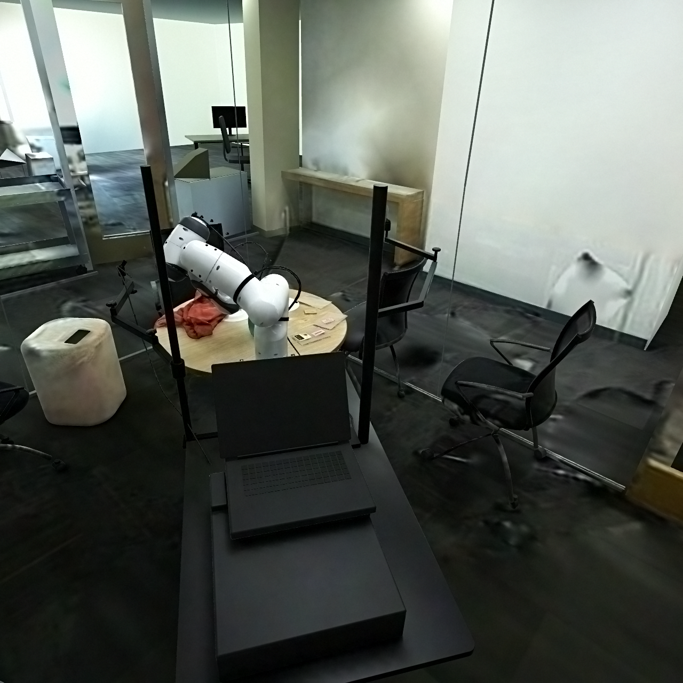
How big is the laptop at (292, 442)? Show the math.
Real span ≈ 43.5 cm
Opposite edges: (281, 356), (304, 528)
Apparent span = sqrt((304 - 281)^2 + (528 - 356)^2) = 174 px
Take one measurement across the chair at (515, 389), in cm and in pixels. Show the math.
Real span ≈ 51.7 cm
Opposite edges: (455, 367), (555, 405)
Apparent span = sqrt((555 - 455)^2 + (405 - 367)^2) = 107 px
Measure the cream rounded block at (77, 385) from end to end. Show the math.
Real span ≈ 63.5 cm
Opposite edges: (60, 318), (87, 425)
Apparent span = sqrt((87 - 60)^2 + (425 - 318)^2) = 110 px
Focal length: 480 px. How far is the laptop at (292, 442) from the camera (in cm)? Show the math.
Depth = focal length * real span / apparent span = 480 * 43.5 / 174 = 120.0 cm
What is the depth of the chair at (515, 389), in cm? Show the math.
Depth = focal length * real span / apparent span = 480 * 51.7 / 107 = 231.9 cm
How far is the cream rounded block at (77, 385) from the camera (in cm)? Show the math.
Depth = focal length * real span / apparent span = 480 * 63.5 / 110 = 277.1 cm
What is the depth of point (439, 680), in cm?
164.9
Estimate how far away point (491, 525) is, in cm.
222.3
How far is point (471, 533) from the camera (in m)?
2.18
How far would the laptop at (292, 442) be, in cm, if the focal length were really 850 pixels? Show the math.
Depth = focal length * real span / apparent span = 850 * 43.5 / 174 = 212.5 cm
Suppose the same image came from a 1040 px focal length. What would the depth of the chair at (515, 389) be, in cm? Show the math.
Depth = focal length * real span / apparent span = 1040 * 51.7 / 107 = 502.5 cm
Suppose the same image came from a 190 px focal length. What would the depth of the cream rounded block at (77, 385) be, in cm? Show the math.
Depth = focal length * real span / apparent span = 190 * 63.5 / 110 = 109.7 cm
